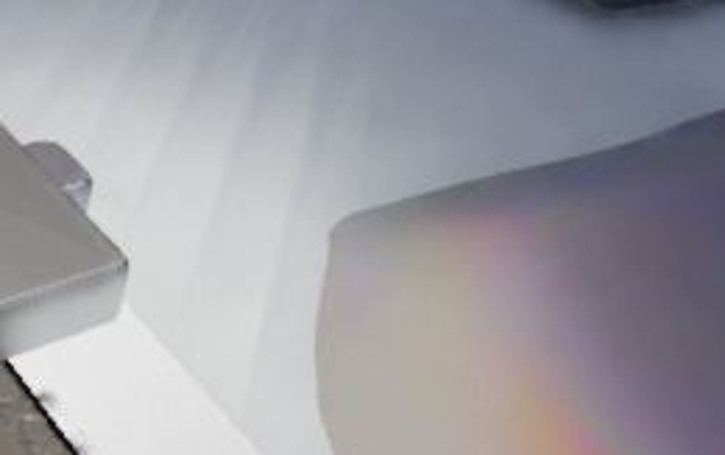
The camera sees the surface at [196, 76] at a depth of 23.7 cm.
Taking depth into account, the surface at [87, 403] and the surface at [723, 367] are 8.7 cm apart.
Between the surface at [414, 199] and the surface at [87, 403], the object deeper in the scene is the surface at [414, 199].
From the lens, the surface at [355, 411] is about 16.5 cm away.
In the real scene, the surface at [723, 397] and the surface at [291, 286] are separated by 6.4 cm, point to point.
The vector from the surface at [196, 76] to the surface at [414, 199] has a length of 5.4 cm.
